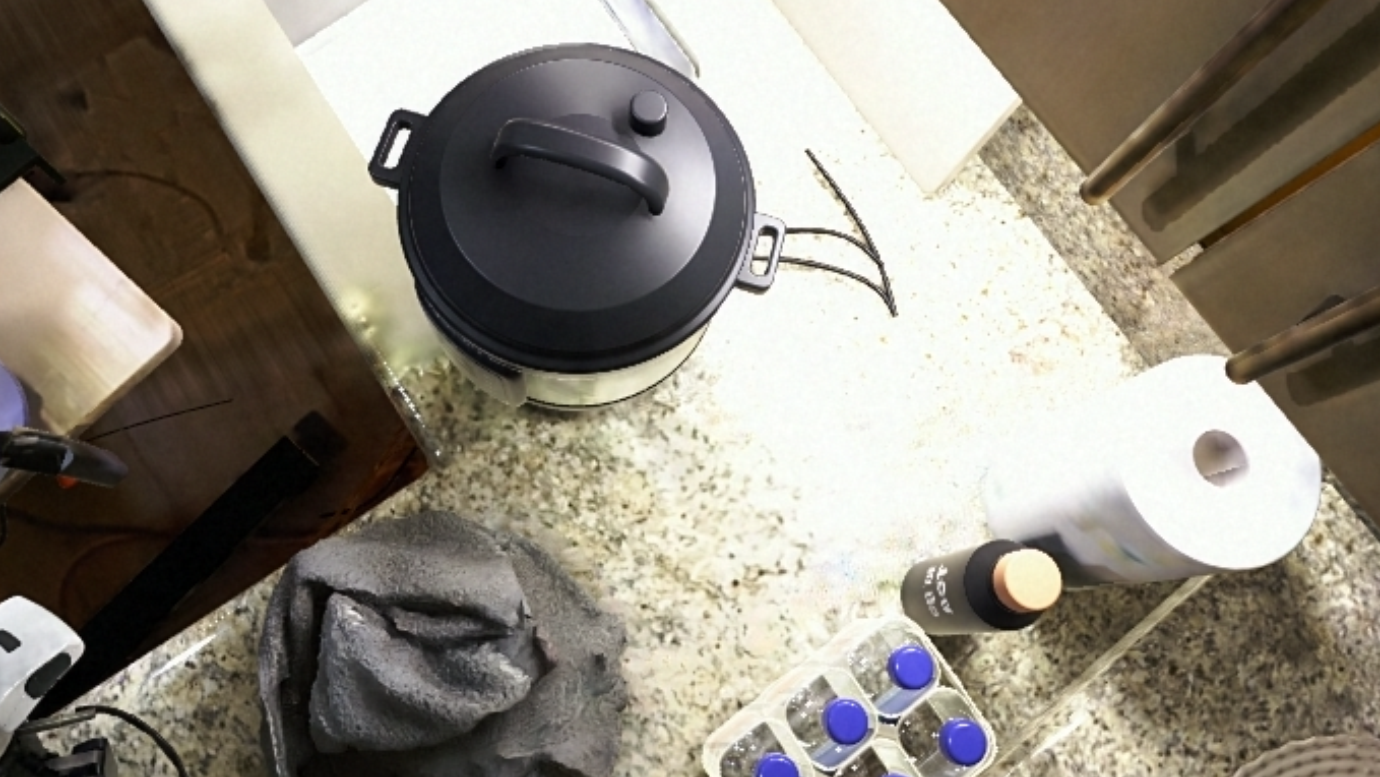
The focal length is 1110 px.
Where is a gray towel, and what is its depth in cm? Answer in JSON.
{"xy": [379, 643], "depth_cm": 83.8}
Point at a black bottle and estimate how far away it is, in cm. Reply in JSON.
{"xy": [954, 576], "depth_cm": 85.6}
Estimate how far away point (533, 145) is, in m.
0.79
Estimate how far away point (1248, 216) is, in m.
0.48
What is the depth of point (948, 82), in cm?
103.2
